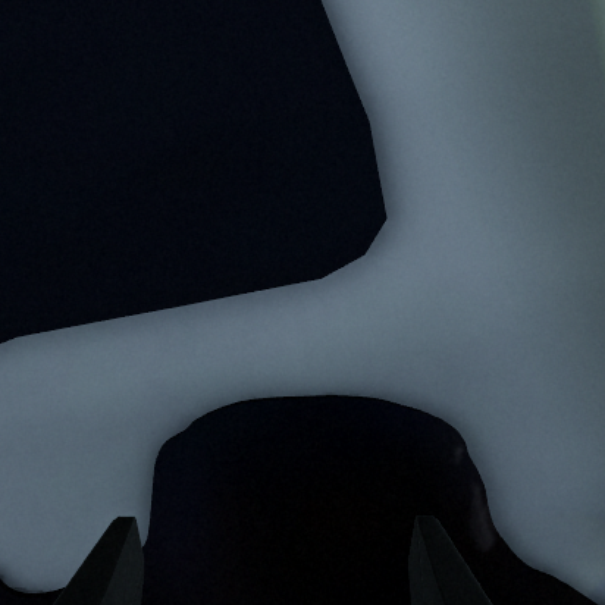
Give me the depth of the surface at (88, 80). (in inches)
7.5 inches
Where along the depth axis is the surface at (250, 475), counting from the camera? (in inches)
9.5 inches
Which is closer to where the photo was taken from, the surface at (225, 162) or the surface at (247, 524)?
the surface at (225, 162)
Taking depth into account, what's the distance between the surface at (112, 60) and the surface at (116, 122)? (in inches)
0.6 inches
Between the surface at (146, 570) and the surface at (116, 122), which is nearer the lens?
the surface at (116, 122)
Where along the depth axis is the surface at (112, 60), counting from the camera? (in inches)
7.4 inches
